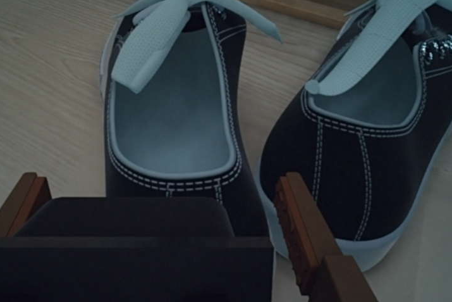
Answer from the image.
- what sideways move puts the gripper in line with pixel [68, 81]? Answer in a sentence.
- The arm's lateral step to align the jaws with pixel [68, 81] is 7.7 cm left.
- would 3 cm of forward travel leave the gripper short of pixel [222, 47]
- Yes.
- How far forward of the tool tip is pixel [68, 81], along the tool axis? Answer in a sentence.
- The gripper's remaining advance to be level with pixel [68, 81] is 16.4 cm.
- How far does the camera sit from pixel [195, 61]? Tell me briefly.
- In camera coordinates, pixel [195, 61] has a depth of 23.7 cm.
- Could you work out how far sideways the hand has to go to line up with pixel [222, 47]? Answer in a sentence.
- Compared with the fingertips, pixel [222, 47] sits off to the side by 2.4 cm right.
